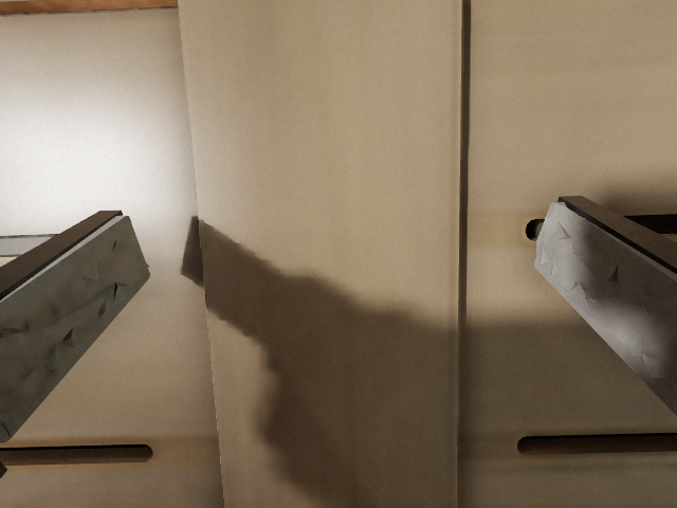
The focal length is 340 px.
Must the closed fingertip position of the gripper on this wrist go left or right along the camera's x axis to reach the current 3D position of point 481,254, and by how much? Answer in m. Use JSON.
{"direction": "right", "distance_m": 0.036}

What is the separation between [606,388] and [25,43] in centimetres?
16.7

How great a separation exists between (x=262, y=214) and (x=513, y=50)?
69 mm

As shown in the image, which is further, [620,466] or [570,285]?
[620,466]

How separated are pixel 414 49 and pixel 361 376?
0.077 metres

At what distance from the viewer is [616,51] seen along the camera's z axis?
0.259 feet

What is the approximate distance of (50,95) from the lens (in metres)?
0.082

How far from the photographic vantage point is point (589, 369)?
0.090 m

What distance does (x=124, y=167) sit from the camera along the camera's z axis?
0.275ft

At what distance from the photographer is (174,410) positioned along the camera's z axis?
0.093m

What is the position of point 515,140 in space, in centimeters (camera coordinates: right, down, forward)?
(4.2, -2.7, 8.2)

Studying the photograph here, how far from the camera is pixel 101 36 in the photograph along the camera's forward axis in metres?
0.080

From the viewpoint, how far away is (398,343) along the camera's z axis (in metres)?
0.084

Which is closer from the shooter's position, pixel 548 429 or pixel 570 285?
pixel 570 285

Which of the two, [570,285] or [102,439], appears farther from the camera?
[102,439]

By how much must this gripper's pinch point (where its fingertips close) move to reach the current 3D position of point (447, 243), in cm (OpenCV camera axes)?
(2.6, 0.0, 0.9)

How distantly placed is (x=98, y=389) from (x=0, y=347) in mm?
61

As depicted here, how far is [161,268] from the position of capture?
8.7cm

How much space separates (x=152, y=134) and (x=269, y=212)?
1.35 inches

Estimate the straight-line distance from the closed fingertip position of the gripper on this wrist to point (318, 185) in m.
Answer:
0.016

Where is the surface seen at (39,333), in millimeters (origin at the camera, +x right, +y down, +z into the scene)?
(-42, 11, 48)

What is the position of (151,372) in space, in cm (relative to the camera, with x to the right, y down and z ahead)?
(-5.0, 3.1, 9.1)

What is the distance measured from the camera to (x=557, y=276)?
0.216 ft

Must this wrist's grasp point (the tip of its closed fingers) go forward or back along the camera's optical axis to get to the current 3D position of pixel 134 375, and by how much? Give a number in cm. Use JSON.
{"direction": "forward", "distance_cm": 1.9}

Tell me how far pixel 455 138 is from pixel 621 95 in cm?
4.1
